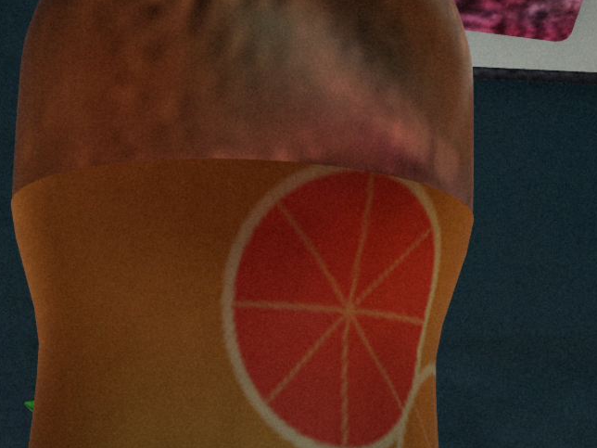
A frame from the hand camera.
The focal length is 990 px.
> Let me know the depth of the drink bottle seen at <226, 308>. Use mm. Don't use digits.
one hundred fifteen millimetres
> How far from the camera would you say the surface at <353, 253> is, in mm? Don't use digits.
one hundred eighteen millimetres
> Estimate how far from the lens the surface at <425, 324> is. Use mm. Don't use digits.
one hundred twenty-nine millimetres
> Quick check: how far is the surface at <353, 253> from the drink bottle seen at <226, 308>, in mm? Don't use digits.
seventeen millimetres
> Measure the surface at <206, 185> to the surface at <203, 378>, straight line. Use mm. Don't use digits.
twenty-two millimetres
